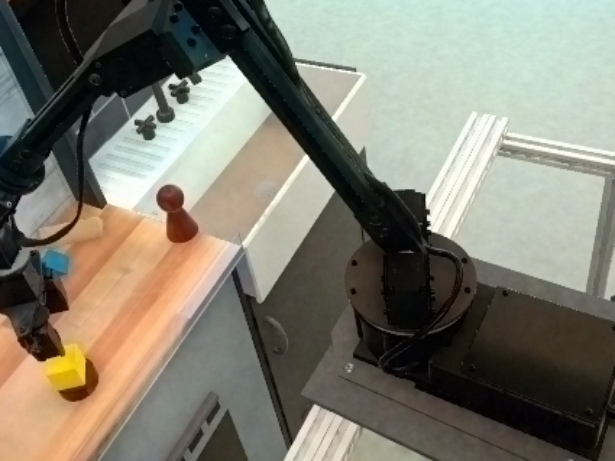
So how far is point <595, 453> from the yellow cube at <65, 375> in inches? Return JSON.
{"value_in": 17.7}
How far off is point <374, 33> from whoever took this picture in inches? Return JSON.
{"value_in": 80.7}
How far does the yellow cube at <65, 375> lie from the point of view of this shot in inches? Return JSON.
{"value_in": 27.2}
